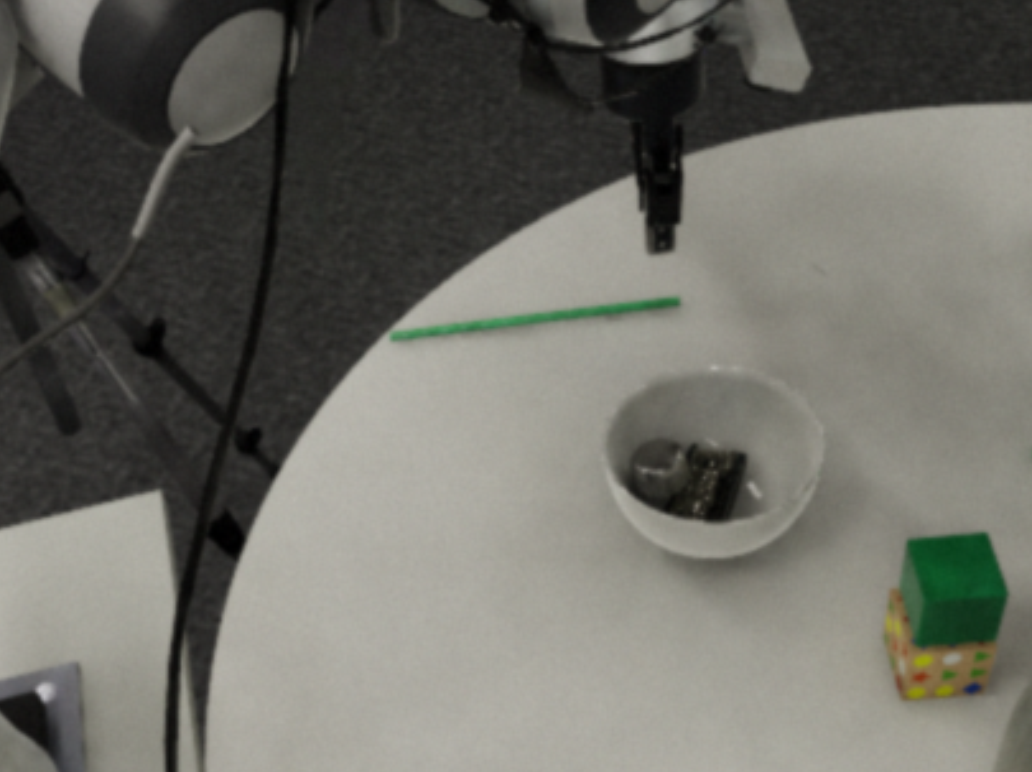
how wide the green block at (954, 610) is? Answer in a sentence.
It's about 65 millimetres across.
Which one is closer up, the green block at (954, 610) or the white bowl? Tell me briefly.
The green block, I think.
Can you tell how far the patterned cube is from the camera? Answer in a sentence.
I'd estimate 949 millimetres.
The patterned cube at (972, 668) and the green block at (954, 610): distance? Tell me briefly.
Roughly 63 millimetres in a straight line.
